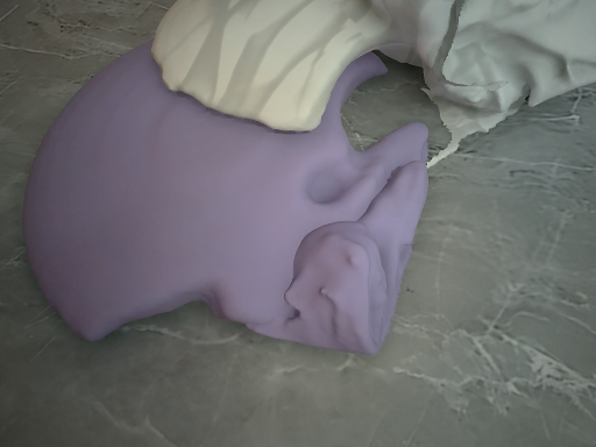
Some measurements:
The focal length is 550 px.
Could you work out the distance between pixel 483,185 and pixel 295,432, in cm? 16.5 cm
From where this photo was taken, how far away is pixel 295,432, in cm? 25.6 cm
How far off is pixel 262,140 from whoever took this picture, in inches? 11.3 in
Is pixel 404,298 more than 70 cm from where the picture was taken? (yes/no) No
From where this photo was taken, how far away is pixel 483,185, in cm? 30.6 cm
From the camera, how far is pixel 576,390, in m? 0.251 m
